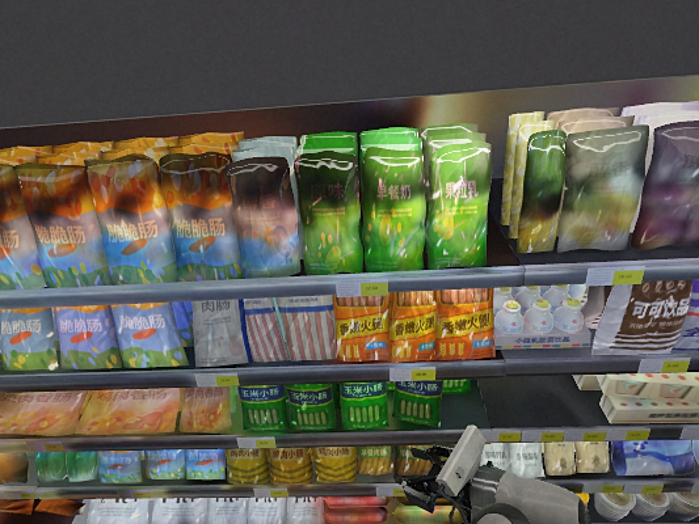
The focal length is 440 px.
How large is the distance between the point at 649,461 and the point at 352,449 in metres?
0.75

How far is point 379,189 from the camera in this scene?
71.2 cm

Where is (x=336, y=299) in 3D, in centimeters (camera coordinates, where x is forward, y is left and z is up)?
(90.4, 2.8, -7.7)

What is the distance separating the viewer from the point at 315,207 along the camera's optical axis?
0.72 metres

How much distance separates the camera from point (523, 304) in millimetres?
946

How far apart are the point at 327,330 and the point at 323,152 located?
14.90 inches

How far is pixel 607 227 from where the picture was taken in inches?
30.03

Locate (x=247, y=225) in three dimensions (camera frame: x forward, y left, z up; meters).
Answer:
(0.737, 0.175, 0.061)

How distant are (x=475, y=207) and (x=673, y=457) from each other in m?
0.93

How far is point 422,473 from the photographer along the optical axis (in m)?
1.17

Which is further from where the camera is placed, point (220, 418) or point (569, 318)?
point (220, 418)

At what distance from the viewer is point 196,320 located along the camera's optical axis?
0.90 metres

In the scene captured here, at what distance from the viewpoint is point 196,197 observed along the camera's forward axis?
2.431 feet

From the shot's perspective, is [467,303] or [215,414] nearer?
[467,303]

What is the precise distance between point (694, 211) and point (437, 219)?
16.81 inches

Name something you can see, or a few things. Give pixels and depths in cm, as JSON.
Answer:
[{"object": "dark purple bag", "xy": [673, 206], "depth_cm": 74.7}, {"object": "yogurt pack", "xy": [644, 408], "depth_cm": 99.5}]

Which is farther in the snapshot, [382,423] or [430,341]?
[382,423]

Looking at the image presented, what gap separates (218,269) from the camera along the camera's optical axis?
780 millimetres
